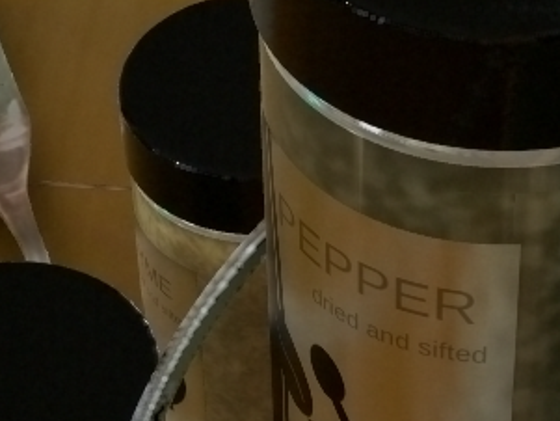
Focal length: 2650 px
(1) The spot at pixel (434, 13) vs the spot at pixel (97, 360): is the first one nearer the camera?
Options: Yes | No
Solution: Yes
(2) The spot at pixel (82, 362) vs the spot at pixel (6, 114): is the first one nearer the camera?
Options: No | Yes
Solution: Yes
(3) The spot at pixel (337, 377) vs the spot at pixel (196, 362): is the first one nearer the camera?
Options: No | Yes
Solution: Yes
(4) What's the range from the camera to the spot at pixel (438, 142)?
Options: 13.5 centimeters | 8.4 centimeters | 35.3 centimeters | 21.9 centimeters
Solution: 21.9 centimeters
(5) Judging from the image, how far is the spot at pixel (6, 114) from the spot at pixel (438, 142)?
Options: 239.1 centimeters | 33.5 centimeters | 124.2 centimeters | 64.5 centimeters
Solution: 33.5 centimeters
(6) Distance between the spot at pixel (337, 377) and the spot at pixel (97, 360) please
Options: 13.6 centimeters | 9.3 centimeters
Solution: 13.6 centimeters
